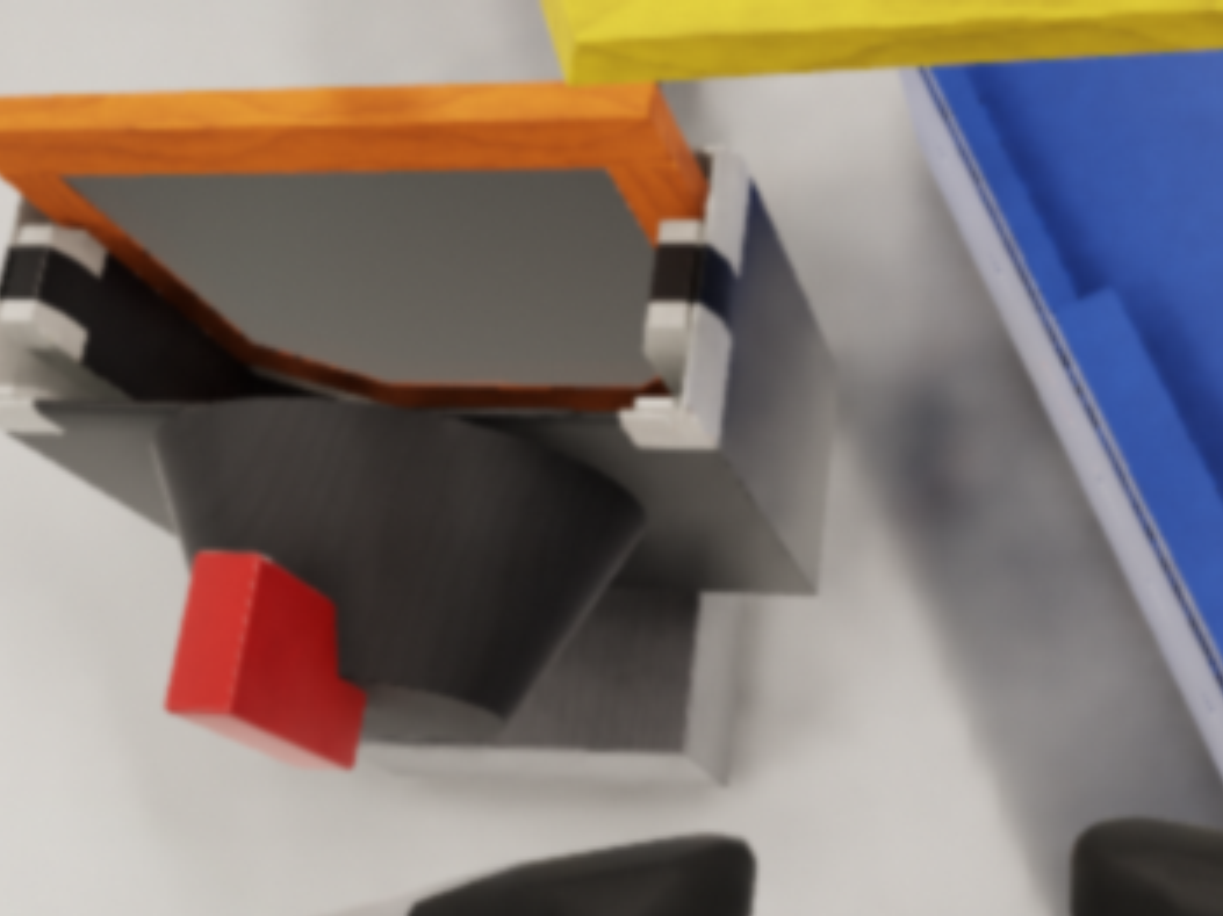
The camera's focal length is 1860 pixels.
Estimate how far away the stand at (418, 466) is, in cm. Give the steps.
Physical span ≈ 15.1 cm
Opposite edges: (63, 466), (829, 466)
Span in the image = 829 - 63 = 766 px
Depth = focal length * physical span / span in the image = 1860 * 15.1 / 766 = 36.7 cm
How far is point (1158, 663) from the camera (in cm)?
41.8
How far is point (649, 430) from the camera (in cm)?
30.6
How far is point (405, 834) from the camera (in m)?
0.445
